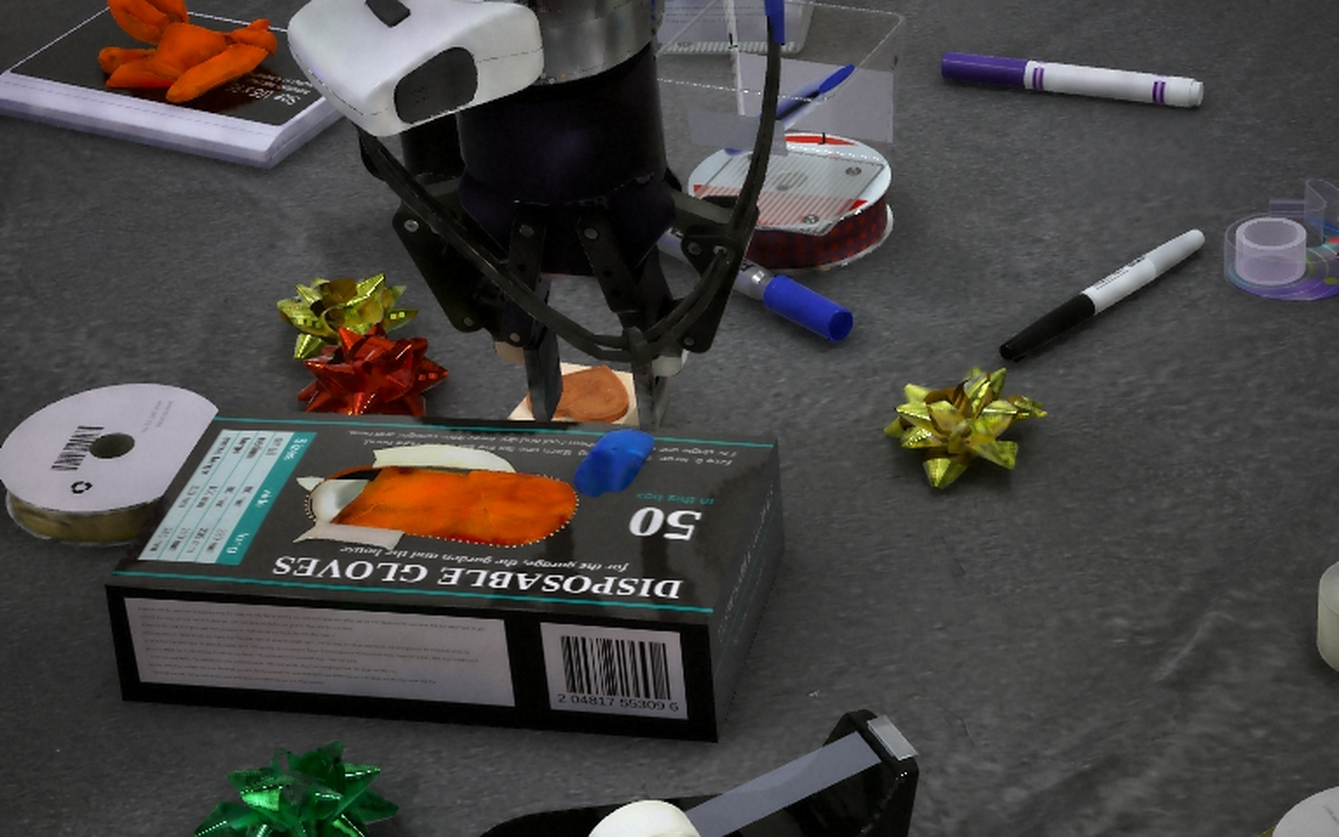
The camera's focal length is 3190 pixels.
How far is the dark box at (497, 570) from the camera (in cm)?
124.7
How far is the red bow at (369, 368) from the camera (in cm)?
143.8
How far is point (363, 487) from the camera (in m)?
1.27
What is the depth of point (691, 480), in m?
1.26
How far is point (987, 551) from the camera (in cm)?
130.3
